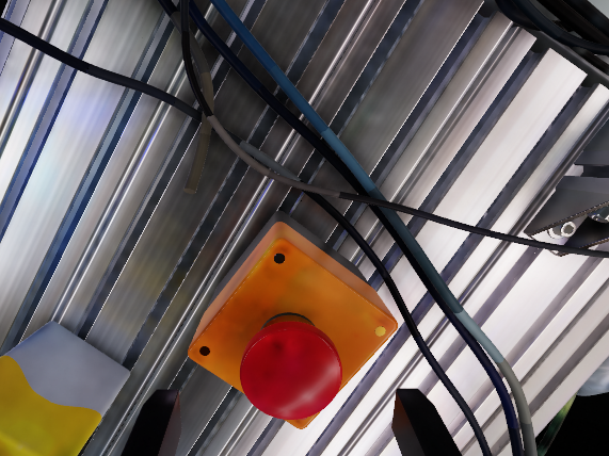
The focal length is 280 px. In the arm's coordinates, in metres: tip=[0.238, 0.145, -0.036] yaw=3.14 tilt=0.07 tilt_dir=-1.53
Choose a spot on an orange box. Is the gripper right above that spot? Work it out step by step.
Orange box: pixel (307, 351)
Going straight down, the gripper lands at: (283, 371)
Error right in the picture ~ 0.009 m
Error up in the picture ~ 0.008 m
Picture right, in the arm's axes = (cos(yaw), sin(yaw)) = (cos(3.14), sin(3.14)) = (-1.000, 0.002)
Picture up, in the arm's axes = (-sin(yaw), cos(yaw)) = (-0.002, -1.000)
Move = error right * picture right + error up * picture up = 0.009 * (-1.000, 0.002) + 0.008 * (-0.002, -1.000) = (-0.009, -0.008) m
New position = tip + move = (0.238, 0.145) + (-0.009, -0.008) = (0.229, 0.137) m
Distance to move = sqrt((-0.009)**2 + (-0.008)**2) = 0.012 m
Lined up (within 0.02 m)? 0.012 < 0.02, so yes
